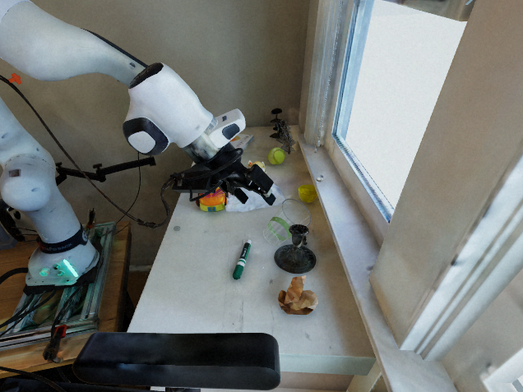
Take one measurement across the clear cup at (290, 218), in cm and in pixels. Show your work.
True size ≈ 12.9 cm
Endpoints: (267, 241), (304, 205)
Size in pixels = √((304 − 267)² + (241 − 205)²) = 52 px
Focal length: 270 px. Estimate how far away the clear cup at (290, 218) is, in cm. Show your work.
Depth = focal length × true size ÷ size in pixels = 270 × 12.9 ÷ 52 = 67.0 cm
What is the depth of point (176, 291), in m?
0.59
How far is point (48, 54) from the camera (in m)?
0.45
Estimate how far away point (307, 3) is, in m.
1.08
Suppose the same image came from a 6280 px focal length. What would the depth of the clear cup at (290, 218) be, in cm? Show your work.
Depth = focal length × true size ÷ size in pixels = 6280 × 12.9 ÷ 52 = 1557.9 cm
